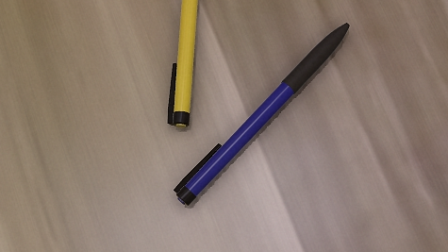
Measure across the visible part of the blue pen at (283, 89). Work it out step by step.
Real size ≈ 14.6 cm
Edges: (178, 200), (347, 22)
Size in pixels = √((347 - 178)² + (200 - 22)²) = 245 px
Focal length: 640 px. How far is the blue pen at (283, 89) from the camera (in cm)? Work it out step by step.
Distance from the camera = focal length · real size / size in pixels = 640 · 14.6 / 245 = 38.1 cm
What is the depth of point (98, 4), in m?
0.403
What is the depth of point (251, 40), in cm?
39.6
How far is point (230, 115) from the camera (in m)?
0.384
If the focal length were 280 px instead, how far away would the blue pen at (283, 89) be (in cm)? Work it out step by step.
Distance from the camera = focal length · real size / size in pixels = 280 · 14.6 / 245 = 16.7 cm
